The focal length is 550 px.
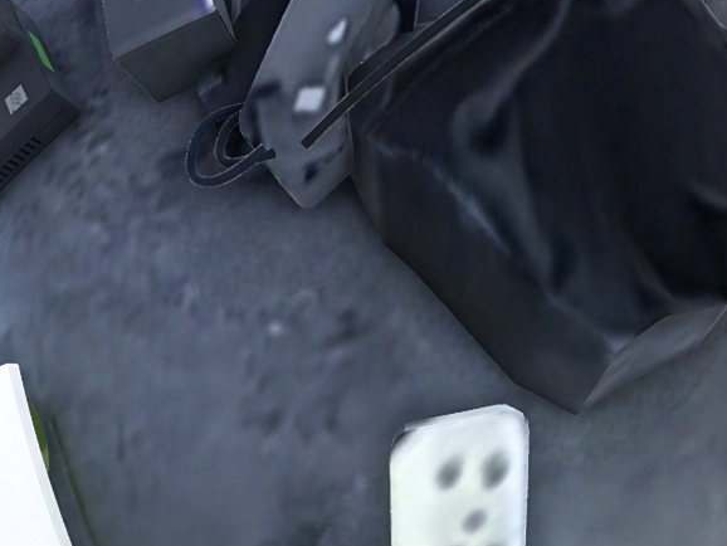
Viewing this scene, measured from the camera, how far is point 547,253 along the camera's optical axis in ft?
0.508

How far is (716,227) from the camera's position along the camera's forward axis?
6.88 inches

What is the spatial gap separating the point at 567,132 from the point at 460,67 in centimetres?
4.0

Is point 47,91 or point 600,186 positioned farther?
point 47,91

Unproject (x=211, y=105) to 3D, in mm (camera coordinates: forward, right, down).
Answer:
(220, -64, -71)

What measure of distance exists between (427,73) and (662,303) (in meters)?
0.108

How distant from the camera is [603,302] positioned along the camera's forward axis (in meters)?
0.155

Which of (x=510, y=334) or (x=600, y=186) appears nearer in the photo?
(x=600, y=186)

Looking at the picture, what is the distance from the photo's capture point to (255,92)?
0.196 metres

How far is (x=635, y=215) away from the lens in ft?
0.567

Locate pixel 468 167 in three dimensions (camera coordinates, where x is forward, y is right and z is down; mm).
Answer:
(160, 31, -31)

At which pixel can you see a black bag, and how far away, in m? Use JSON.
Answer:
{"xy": [589, 131], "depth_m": 0.162}

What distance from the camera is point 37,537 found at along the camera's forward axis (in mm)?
175

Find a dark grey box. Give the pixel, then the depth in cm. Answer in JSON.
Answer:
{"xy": [183, 14], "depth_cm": 19.4}

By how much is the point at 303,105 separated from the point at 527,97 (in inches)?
3.21

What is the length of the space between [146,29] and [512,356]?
0.624ft

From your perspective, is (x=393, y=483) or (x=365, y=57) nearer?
(x=393, y=483)

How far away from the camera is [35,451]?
18.3cm

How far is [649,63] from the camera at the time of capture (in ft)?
0.520
